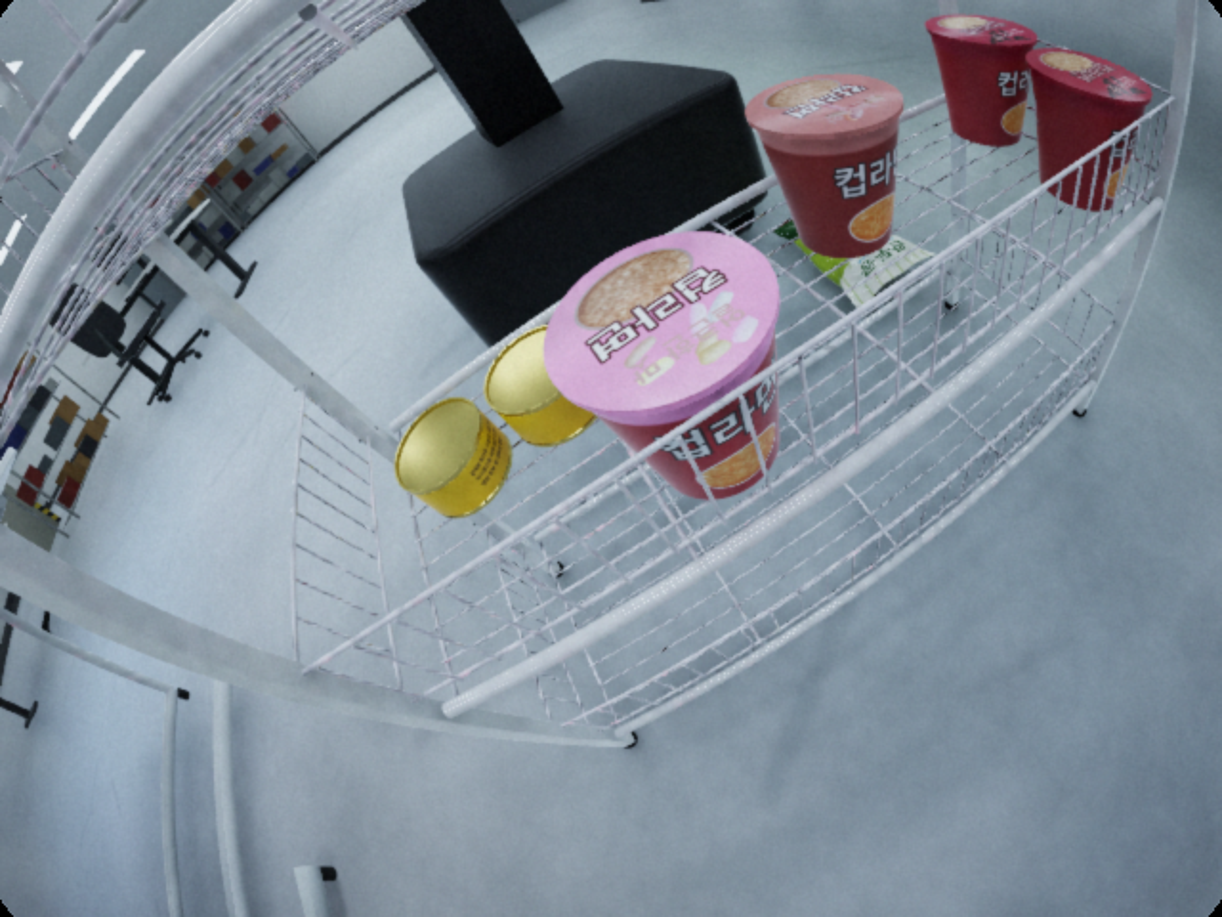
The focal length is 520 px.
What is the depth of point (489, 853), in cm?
49.7
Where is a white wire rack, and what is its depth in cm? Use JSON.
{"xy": [184, 639], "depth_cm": 14.2}
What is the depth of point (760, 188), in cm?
39.3
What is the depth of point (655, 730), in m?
0.515
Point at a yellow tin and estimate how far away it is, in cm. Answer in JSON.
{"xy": [436, 461], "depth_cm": 32.6}
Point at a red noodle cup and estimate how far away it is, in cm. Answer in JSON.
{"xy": [825, 161], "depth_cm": 25.2}
